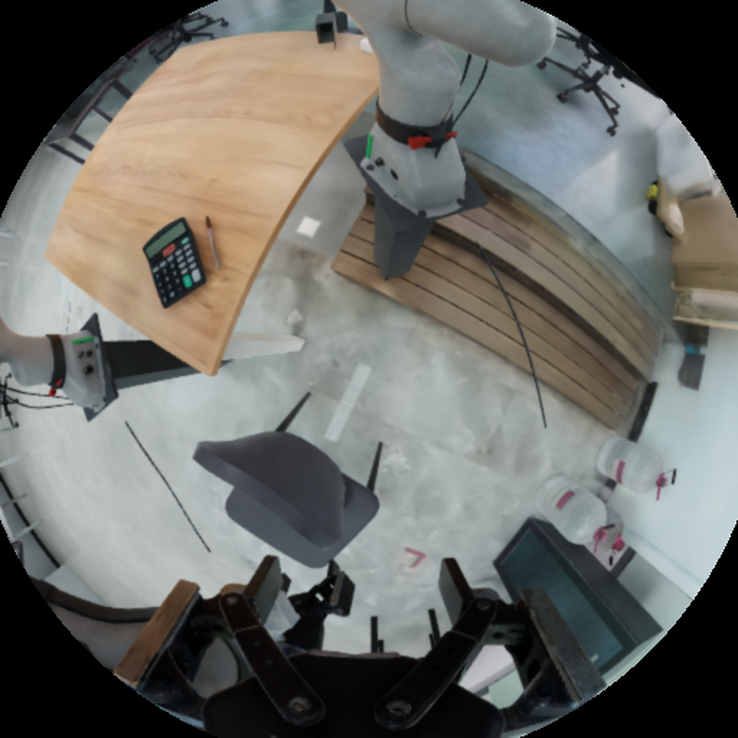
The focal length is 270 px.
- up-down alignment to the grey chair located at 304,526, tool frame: down: 0.140 m
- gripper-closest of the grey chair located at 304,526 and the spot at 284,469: the grey chair located at 304,526
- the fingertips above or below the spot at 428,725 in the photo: above
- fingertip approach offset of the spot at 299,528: 0.280 m
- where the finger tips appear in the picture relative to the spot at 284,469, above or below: below
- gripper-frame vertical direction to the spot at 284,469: down
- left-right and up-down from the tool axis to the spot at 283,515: left: 0.137 m / down: 0.116 m
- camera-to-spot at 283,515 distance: 0.395 m
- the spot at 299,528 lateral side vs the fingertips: left
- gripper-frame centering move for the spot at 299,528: left: 0.113 m / down: 0.143 m
